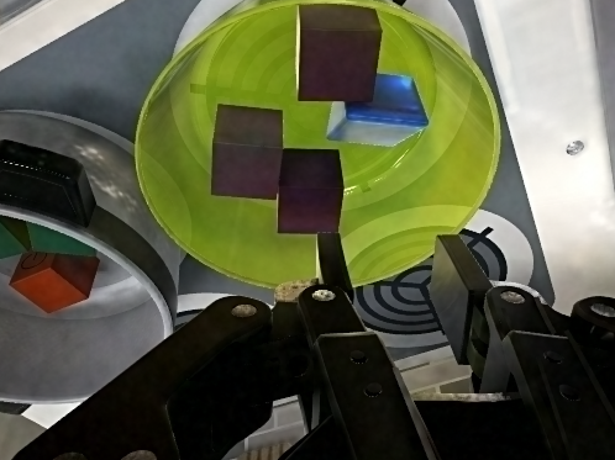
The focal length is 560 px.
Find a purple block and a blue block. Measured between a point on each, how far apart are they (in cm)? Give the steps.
Purple block: at (251, 160), depth ≈ 20.2 cm
Blue block: at (377, 125), depth ≈ 19.0 cm
Difference in the image plane ≈ 4.5 cm
Depth difference = 20.2 - 19.0 = 1.2 cm
Distance = sqrt(difference in the image plane^2 + depth difference^2) = sqrt(4.5^2 + 1.2^2) = 4.7 cm
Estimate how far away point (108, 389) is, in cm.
9.2
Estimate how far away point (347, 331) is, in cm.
10.9
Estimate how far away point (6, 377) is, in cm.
25.7
